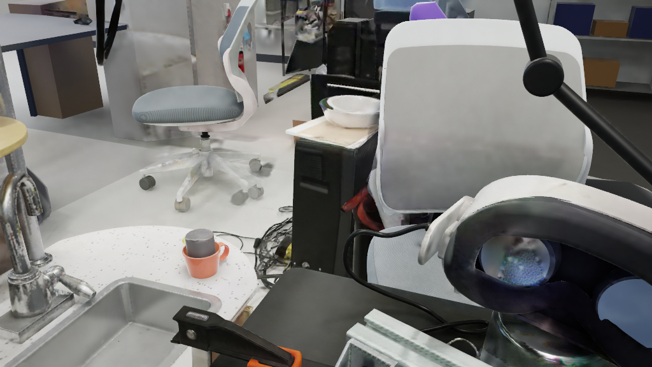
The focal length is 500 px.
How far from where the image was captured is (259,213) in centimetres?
221.9

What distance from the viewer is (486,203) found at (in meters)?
0.34

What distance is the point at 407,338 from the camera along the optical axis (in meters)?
0.36

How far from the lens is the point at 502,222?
319mm

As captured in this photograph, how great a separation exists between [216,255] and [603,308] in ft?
1.80

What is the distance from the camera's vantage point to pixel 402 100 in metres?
1.09

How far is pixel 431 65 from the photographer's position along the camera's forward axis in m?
1.11

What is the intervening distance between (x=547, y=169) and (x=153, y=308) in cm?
86.9

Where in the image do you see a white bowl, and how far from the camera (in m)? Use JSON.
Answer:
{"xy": [344, 109], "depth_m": 1.696}

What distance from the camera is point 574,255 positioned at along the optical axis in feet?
1.15

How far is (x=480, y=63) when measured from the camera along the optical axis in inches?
44.12

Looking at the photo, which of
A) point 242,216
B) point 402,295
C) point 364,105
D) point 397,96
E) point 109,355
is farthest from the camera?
point 242,216

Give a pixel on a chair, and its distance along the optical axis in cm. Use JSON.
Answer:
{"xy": [156, 105], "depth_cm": 218.1}

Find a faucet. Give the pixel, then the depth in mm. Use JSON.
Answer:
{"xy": [10, 204], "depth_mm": 606}

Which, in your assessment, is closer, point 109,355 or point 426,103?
point 109,355

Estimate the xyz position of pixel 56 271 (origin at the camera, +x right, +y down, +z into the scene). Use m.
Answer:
(-0.374, 0.121, 0.686)

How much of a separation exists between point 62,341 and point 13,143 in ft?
0.87

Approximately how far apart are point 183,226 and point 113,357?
4.685 ft

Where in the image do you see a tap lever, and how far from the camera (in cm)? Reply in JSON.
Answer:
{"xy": [70, 281], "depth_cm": 68.6}

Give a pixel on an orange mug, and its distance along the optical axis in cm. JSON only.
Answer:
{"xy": [201, 264], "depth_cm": 74.5}

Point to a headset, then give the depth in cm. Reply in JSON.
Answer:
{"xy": [576, 239], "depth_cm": 30.9}

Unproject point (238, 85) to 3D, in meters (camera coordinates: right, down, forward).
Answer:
(-0.379, -0.425, 2.141)

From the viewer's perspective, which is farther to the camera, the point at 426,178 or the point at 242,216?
the point at 242,216
